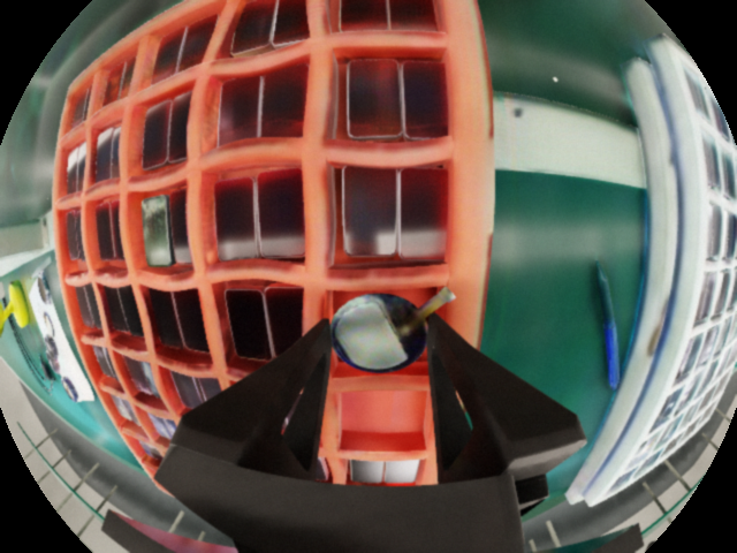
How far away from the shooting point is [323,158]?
0.10 m

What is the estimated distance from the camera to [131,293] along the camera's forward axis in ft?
0.45

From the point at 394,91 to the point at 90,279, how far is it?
24.5cm

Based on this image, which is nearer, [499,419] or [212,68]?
[499,419]

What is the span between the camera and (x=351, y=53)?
9.9 centimetres

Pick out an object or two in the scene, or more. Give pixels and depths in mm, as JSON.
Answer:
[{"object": "round display", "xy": [390, 330], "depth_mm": 112}]

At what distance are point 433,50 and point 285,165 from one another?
9.4cm

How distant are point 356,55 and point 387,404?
0.20 meters

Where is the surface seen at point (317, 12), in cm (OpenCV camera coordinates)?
(-2.5, -13.0, 8.5)

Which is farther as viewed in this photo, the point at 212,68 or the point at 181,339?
the point at 181,339

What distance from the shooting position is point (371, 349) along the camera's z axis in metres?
0.12

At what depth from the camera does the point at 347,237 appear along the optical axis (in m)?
0.12

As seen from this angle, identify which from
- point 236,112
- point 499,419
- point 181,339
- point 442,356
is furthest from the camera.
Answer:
point 181,339

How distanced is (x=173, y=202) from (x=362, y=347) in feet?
0.43

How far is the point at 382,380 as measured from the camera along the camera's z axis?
12.9 cm

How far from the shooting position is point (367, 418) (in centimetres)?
16.2

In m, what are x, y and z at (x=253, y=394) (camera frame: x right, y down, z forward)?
(-0.028, 0.029, 0.057)

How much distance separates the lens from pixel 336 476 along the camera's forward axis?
0.505 ft
